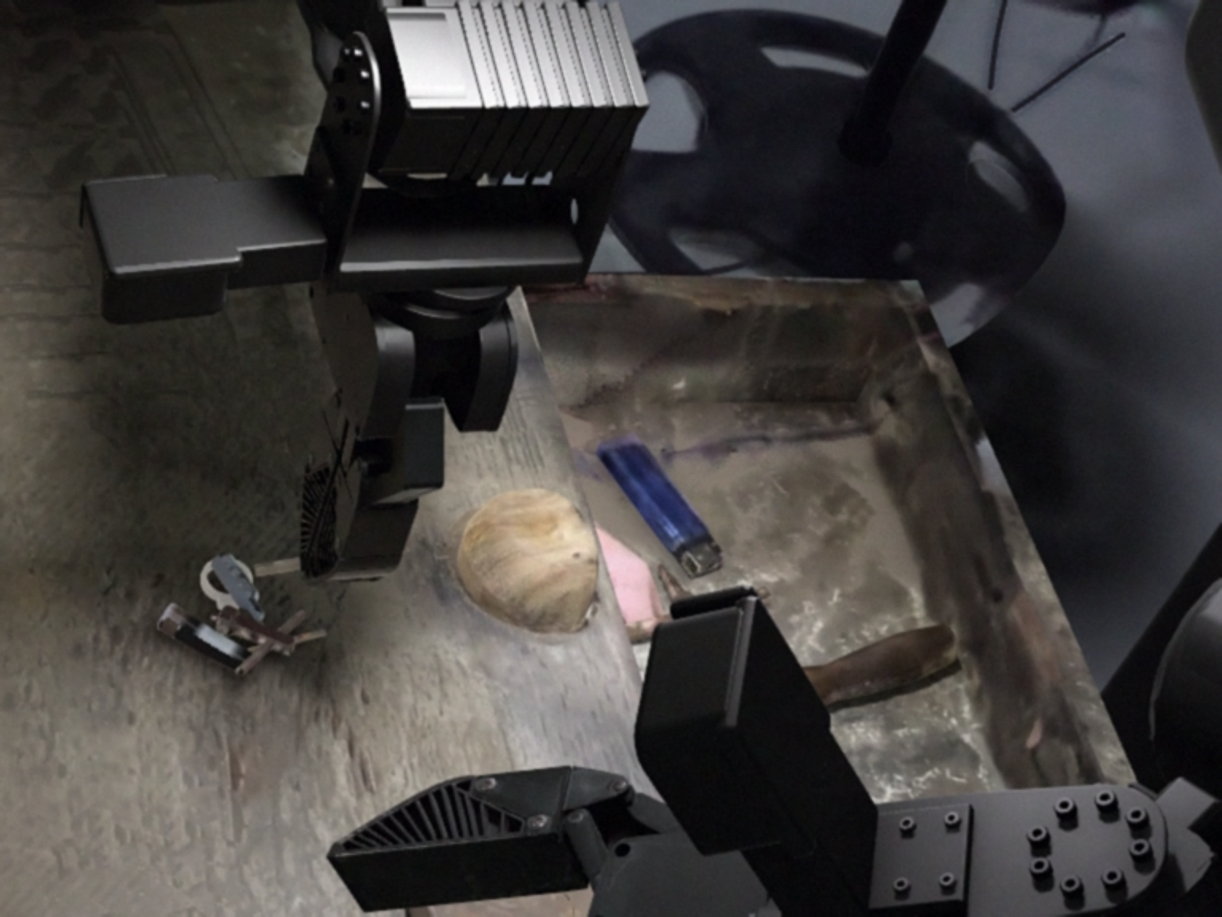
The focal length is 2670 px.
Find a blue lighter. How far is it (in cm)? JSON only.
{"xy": [659, 503], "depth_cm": 134.7}
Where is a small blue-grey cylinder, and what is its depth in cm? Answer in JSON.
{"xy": [220, 567], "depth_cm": 109.9}
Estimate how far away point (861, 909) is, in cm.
61.4
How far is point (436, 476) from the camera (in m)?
0.965
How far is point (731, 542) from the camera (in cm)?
136.0
